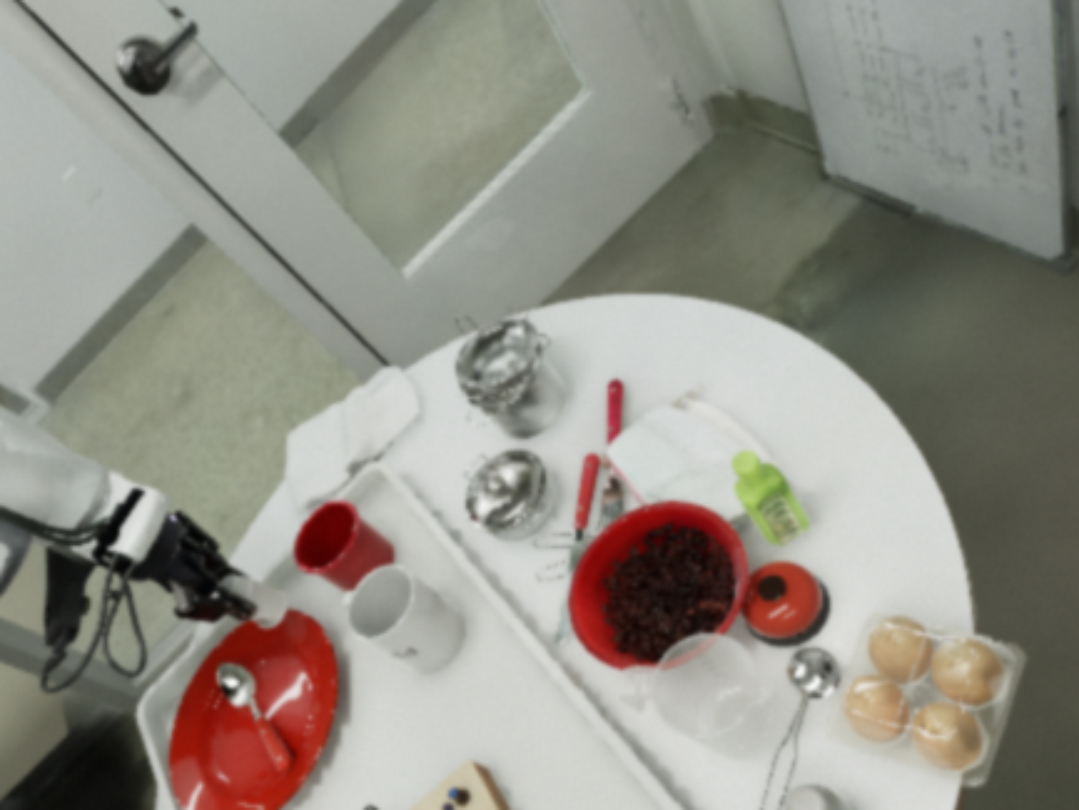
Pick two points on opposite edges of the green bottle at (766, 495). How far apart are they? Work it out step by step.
Actual size: about 3.9 cm
Edges: (745, 509), (787, 482)
Size in pixels = sqrt((787 - 745)^2 + (509 - 482)^2) = 50 px
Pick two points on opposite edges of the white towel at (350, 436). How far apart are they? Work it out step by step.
Actual size: about 21.1 cm
Edges: (286, 481), (415, 392)
Size in pixels = sqrt((415 - 286)^2 + (481 - 392)^2) = 157 px
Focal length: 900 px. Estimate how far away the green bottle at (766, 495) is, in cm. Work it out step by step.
Distance = focal length * actual size / size in pixels = 900 * 3.9 / 50 = 70.2 cm
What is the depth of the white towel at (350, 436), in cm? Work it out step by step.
Distance = focal length * actual size / size in pixels = 900 * 21.1 / 157 = 121.0 cm
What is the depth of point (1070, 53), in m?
1.264
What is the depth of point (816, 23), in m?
1.621
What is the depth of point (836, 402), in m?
0.828
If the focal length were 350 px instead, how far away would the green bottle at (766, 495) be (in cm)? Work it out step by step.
Distance = focal length * actual size / size in pixels = 350 * 3.9 / 50 = 27.3 cm
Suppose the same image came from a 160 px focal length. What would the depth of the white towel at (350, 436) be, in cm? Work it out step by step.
Distance = focal length * actual size / size in pixels = 160 * 21.1 / 157 = 21.5 cm
